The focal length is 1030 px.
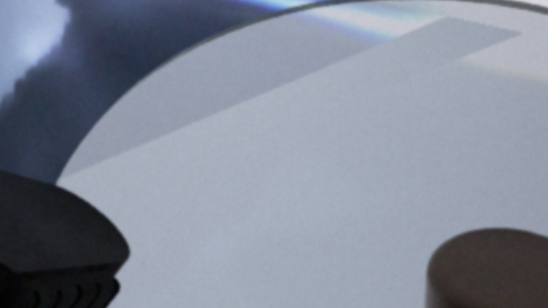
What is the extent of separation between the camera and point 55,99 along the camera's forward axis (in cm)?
11.4

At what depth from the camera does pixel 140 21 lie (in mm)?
107

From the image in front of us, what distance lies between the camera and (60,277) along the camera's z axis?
0.319 feet

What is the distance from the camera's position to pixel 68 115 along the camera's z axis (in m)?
0.115

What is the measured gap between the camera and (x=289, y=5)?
10.2cm

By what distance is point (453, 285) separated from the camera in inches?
3.79

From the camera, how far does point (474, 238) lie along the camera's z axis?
10.3 cm

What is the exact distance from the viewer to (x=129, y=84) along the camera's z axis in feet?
0.363

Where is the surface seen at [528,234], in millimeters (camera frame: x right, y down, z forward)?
(26, 8, 103)

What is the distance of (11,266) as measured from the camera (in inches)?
3.55
